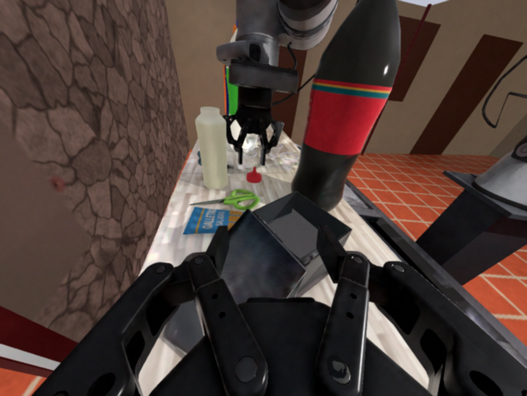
Input: Work out how far the green handled scissors located at column 232, row 200 is from the camera's viewpoint.
Output: approximately 345 mm
Input: Work out how far the cream squeeze bottle located at column 217, row 172 is from the camera's viewpoint.
Output: approximately 362 mm
Input: Work out how far the dark cola bottle located at column 350, row 115 is from the camera's viewpoint.
Output: approximately 225 mm
Input: How wide must the gripper open to fit around the cream squeeze bottle located at column 217, row 172?
Output: approximately 51 mm
Input: Please tell me how long the cream squeeze bottle located at column 217, row 172 is.
Output: approximately 164 mm
